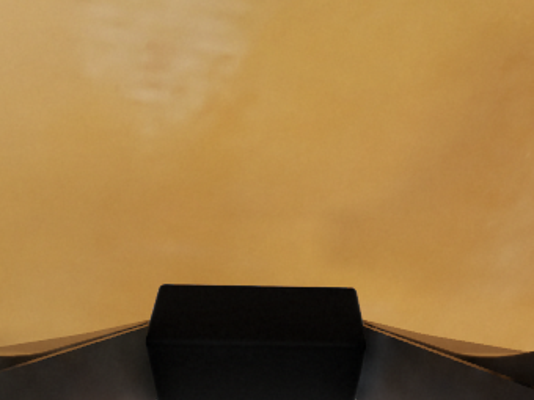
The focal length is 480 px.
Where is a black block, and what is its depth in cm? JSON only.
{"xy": [280, 336], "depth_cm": 10.7}
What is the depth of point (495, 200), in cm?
17.6
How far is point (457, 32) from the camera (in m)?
0.142
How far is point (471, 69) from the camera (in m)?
0.148
